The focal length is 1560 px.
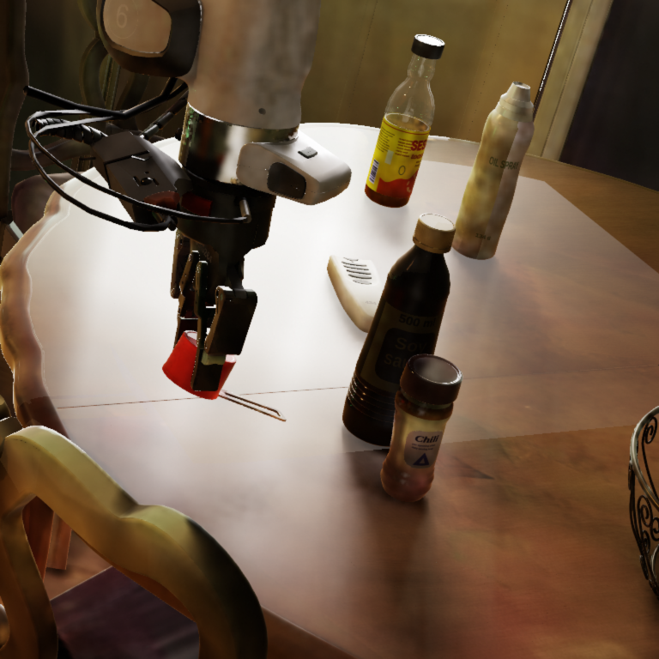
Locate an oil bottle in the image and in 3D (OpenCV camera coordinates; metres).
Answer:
[403, 111], at (0.085, -0.251, 1.787)

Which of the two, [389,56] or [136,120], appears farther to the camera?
[136,120]

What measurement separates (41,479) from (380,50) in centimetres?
184.6

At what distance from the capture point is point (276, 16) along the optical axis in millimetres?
1119

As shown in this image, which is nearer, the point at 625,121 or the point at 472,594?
the point at 472,594

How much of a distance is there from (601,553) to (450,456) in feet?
0.54

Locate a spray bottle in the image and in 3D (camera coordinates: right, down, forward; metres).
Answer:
(496, 144), at (0.183, -0.203, 1.711)

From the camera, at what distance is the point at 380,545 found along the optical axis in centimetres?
124.9

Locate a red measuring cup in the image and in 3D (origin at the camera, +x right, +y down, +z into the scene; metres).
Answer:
(185,358), at (-0.115, 0.023, 1.249)

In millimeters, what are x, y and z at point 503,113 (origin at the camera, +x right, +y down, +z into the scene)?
(190, -236, 1705)

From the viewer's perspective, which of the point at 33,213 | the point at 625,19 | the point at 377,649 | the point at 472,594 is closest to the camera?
the point at 377,649

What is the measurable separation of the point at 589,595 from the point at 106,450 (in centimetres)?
40.9

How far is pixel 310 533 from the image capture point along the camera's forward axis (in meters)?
1.24

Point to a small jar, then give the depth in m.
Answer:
(411, 471), 1.297 m

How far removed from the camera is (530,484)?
54.50 inches

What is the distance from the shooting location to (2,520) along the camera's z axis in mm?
1028

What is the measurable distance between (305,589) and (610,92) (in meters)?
1.62

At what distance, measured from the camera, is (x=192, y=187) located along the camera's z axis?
117.4cm

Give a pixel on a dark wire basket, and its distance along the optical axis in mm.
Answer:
[640,476], 1213 mm

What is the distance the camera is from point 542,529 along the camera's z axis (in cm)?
132.5

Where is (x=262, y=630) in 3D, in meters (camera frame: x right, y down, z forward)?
(-0.040, 0.181, 0.937)

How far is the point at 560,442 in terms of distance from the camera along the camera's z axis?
1.46 m
